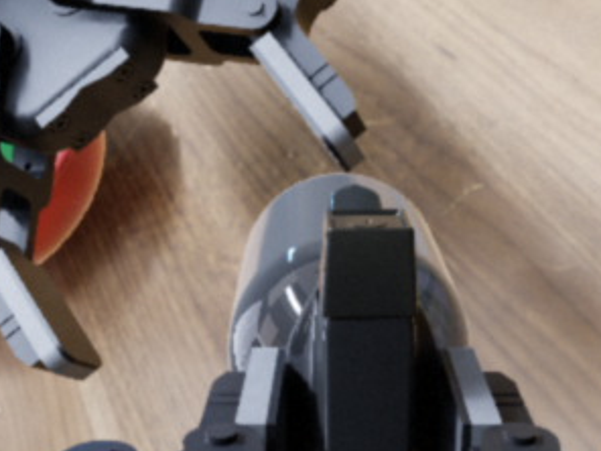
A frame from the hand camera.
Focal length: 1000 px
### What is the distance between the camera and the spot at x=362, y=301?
Approx. 16.0 cm

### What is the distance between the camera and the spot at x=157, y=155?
Approx. 52.7 cm

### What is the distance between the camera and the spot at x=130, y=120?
Approx. 55.8 cm

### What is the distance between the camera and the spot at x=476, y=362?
Approx. 18.4 cm

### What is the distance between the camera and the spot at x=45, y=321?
Approx. 26.2 cm

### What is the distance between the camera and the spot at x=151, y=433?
Approx. 41.5 cm

